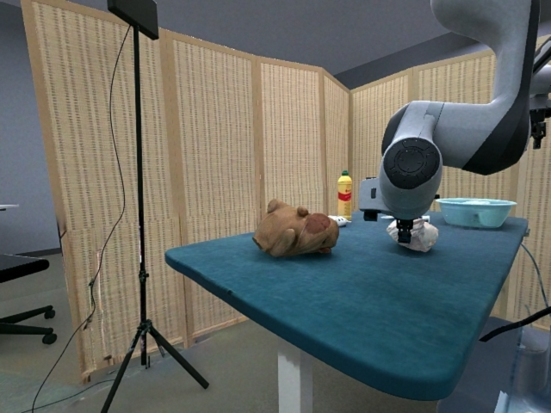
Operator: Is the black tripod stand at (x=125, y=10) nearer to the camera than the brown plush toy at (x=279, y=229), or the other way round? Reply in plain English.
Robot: The brown plush toy, by the look of it.
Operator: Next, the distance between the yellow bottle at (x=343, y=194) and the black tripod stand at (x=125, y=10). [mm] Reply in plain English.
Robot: I'd say 1119 mm.
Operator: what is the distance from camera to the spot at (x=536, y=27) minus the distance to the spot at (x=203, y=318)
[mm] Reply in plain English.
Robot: Something like -1162 mm.
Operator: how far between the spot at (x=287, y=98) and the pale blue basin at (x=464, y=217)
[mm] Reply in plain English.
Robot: 1183 mm or so.
